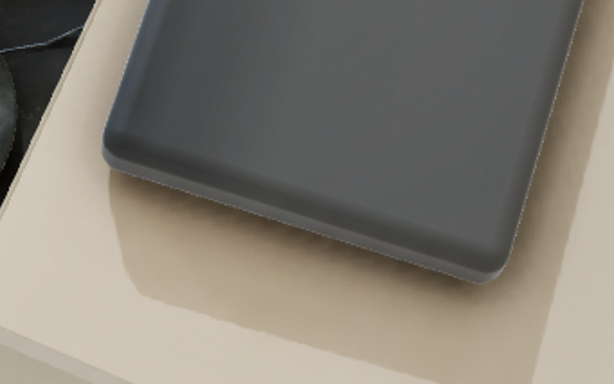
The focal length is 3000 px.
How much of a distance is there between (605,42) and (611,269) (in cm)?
5.1

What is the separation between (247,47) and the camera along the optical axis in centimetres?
62.9

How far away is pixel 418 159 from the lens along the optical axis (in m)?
0.626

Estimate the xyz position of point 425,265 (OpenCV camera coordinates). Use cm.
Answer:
(2.5, 1.5, 63.3)

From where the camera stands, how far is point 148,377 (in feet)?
2.057

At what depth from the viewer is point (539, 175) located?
0.648 metres

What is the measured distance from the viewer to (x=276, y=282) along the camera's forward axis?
635mm

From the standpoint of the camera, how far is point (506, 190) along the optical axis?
627 millimetres

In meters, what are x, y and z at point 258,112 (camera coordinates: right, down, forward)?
(-0.010, -0.016, 0.625)

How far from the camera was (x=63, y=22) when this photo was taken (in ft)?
4.726

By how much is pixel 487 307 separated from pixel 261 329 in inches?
1.89

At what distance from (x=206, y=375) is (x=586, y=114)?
0.332ft

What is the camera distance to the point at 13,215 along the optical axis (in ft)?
2.078

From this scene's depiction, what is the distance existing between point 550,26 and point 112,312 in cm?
11.1

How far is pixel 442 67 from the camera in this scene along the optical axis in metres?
0.633

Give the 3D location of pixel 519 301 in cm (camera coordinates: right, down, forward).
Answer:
(4.5, 2.3, 64.0)
